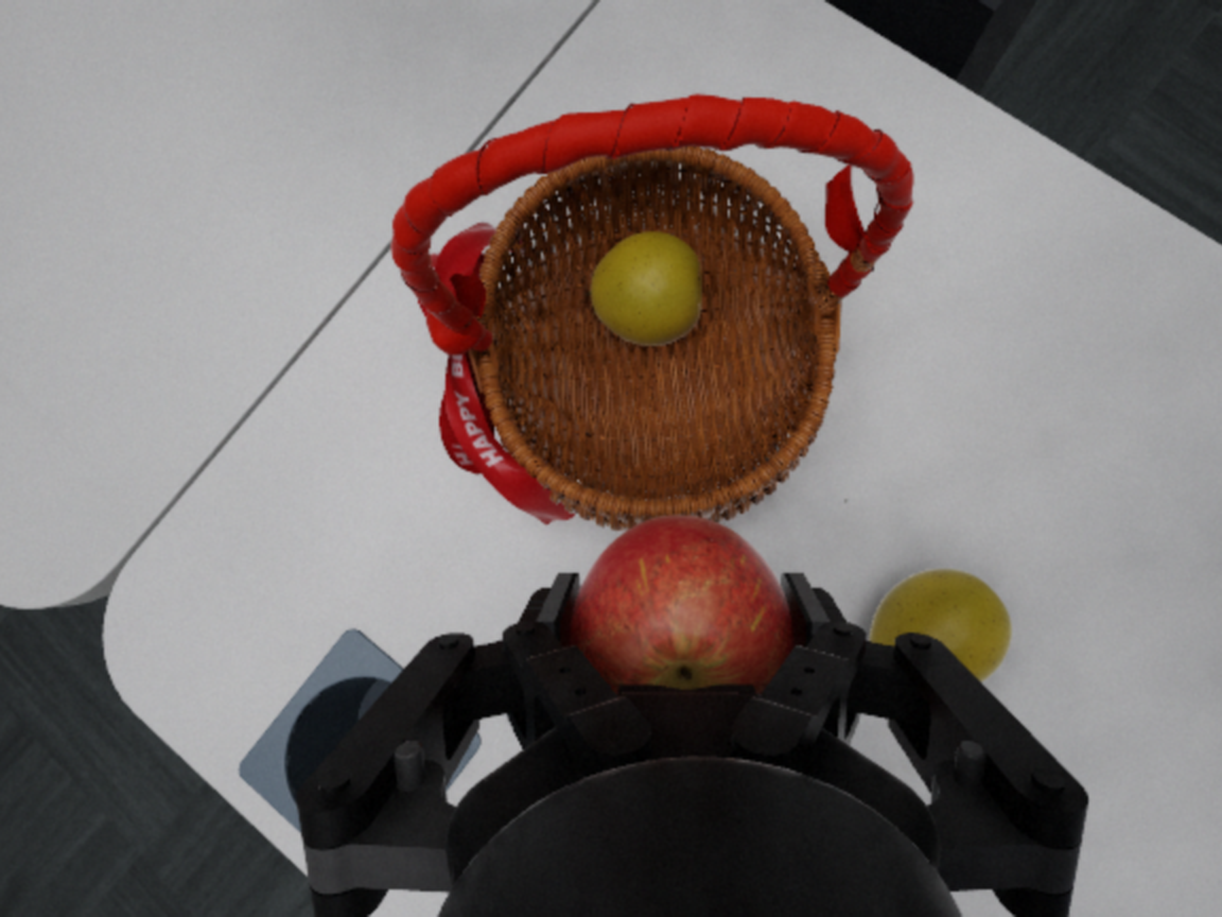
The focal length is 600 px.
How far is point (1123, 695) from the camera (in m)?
0.321
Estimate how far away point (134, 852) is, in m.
1.057
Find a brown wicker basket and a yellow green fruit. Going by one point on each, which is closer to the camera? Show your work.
Brown wicker basket: pixel (658, 412), depth ≈ 34.9 cm
Yellow green fruit: pixel (622, 291), depth ≈ 30.0 cm
Depths: 30.0 < 34.9
Closer: yellow green fruit
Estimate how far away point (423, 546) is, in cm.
35.0
